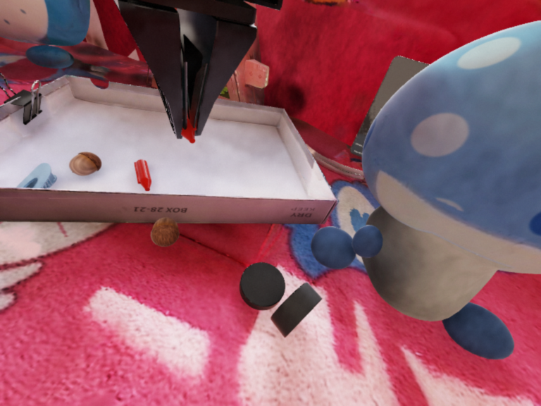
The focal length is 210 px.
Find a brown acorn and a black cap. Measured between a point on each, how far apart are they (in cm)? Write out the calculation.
Brown acorn: pixel (163, 232), depth: about 14.3 cm
Black cap: pixel (287, 321), depth: about 11.3 cm
Difference in the image plane: about 9.3 cm
Depth difference = 14.3 - 11.3 = 3.0 cm
Distance = sqrt(difference in the image plane^2 + depth difference^2) = sqrt(9.3^2 + 3.0^2) = 9.8 cm
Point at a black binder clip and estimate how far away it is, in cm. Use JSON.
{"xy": [30, 103], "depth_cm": 19.8}
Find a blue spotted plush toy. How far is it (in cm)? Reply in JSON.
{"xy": [437, 139], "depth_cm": 9.1}
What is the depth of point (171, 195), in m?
0.147
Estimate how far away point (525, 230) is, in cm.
8.6
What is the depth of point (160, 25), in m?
0.083
